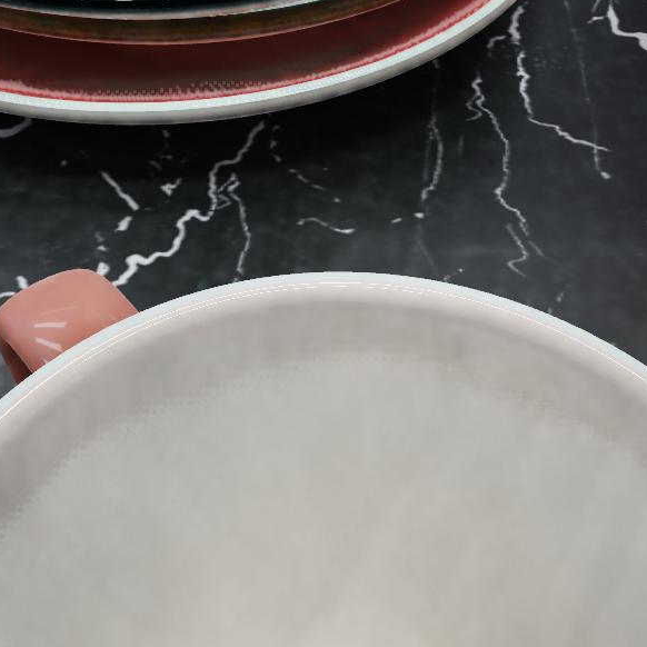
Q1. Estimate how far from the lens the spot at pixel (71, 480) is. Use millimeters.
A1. 73 millimeters

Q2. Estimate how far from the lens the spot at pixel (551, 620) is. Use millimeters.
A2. 94 millimeters

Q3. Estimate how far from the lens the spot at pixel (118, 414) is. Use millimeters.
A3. 73 millimeters

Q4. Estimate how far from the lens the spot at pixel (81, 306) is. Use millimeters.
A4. 90 millimeters

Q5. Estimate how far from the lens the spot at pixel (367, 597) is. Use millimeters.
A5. 114 millimeters

